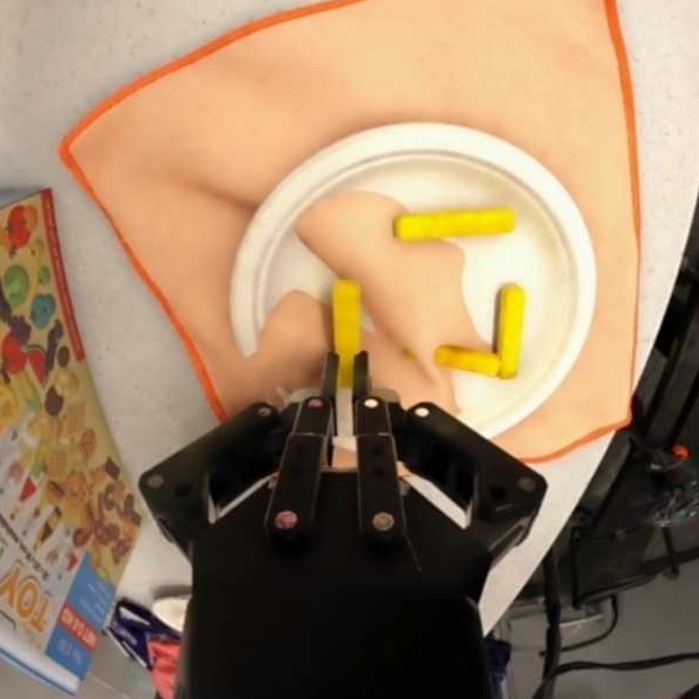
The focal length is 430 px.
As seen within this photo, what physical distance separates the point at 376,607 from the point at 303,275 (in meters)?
0.157

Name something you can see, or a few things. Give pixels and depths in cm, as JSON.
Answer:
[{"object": "toy fry", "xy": [346, 345], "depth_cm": 18.7}, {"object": "white plate", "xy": [453, 181], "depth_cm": 17.0}]

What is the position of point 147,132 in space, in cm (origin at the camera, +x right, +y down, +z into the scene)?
(-9.3, -9.6, 16.0)

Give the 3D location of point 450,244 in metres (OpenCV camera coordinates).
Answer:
(0.047, -0.049, 0.188)

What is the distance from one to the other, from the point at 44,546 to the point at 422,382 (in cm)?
24.2

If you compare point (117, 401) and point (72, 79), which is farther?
point (117, 401)

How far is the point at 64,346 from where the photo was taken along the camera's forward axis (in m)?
0.216

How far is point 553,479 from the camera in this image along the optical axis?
28.5 cm

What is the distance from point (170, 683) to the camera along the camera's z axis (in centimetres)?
42.2

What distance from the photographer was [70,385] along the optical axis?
8.81 inches

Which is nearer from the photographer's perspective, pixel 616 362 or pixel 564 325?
pixel 564 325

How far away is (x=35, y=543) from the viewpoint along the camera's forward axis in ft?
0.584

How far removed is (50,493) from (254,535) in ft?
0.587

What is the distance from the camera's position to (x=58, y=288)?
20.4 centimetres

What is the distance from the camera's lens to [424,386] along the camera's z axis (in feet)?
0.734

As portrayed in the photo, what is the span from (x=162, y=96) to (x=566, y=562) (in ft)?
4.957

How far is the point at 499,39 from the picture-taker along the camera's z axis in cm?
13.9

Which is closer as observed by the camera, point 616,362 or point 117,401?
point 616,362
